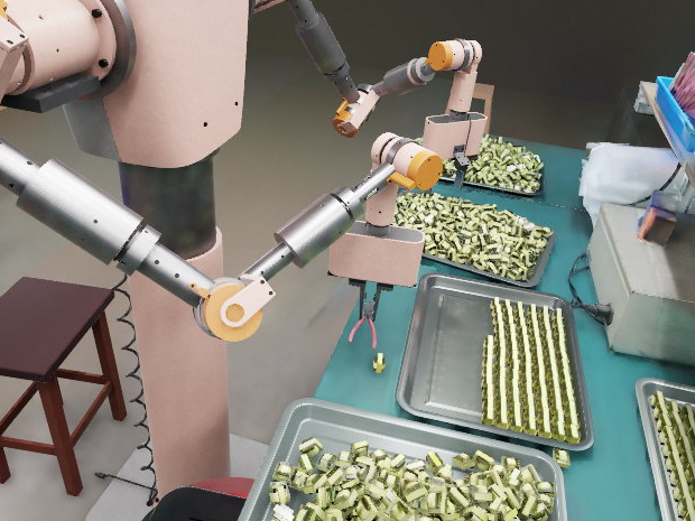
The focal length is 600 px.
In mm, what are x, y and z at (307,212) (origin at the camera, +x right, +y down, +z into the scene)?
(-52, -63, 779)

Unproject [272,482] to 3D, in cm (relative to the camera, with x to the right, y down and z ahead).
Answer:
(-9.6, 28.6, 77.0)

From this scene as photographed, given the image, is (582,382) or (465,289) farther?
(465,289)

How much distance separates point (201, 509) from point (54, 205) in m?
0.588

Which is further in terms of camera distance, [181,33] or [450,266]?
[450,266]

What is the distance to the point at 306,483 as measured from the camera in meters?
0.724

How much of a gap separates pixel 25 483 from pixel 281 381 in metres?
0.765

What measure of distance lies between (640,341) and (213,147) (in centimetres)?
79.0

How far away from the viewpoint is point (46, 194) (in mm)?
615

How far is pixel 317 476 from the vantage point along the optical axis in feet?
2.382

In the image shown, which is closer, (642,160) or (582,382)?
(582,382)

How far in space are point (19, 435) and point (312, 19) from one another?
1387 mm

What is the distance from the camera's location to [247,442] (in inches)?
67.12

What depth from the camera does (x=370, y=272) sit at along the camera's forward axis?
0.951m

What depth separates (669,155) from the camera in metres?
1.388

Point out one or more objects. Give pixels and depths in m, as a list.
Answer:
- wooden stool (34, 316): 1.439 m
- component rows (555, 359): 1.009 m

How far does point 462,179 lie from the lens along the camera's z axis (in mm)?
1354

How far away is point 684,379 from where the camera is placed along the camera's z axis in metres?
1.019
